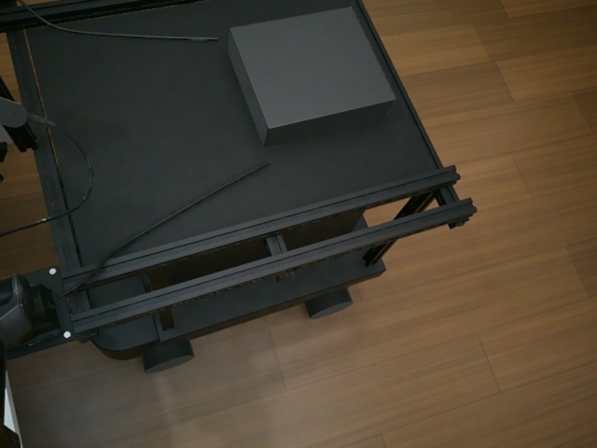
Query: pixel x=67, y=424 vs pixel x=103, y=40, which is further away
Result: pixel x=67, y=424
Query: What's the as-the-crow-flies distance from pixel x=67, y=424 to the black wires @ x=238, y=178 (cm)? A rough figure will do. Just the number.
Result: 95
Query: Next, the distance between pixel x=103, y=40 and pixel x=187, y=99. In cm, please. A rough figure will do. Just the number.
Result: 21
